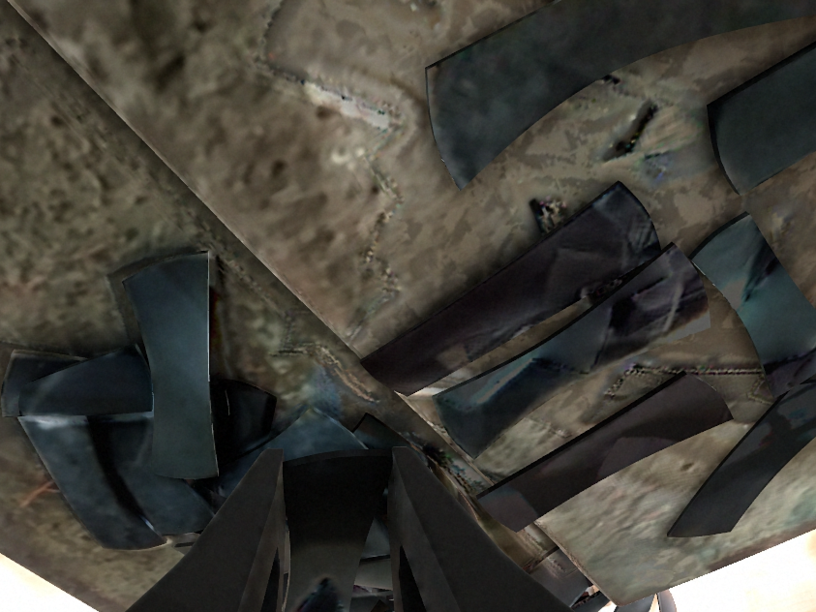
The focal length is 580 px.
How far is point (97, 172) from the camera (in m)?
0.11
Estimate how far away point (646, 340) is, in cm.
12.0
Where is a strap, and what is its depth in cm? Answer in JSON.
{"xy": [167, 290], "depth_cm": 12.3}
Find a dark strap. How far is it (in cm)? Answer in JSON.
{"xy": [538, 375], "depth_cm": 12.3}
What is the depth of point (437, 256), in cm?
10.8
